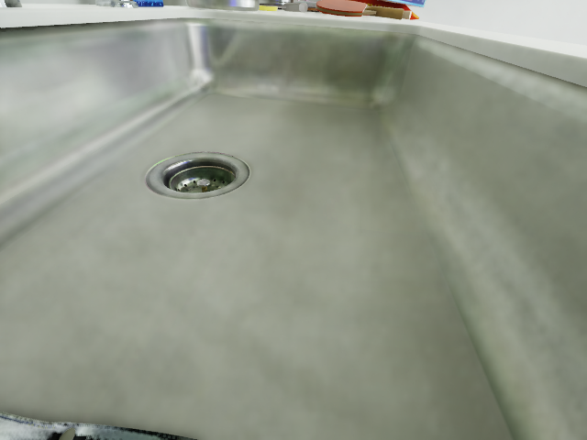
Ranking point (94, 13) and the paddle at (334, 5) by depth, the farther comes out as the paddle at (334, 5).
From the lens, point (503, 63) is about 248 mm away.
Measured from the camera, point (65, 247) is 224 mm away.
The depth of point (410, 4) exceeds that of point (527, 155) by 918 mm.
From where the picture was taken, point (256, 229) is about 258 mm away.
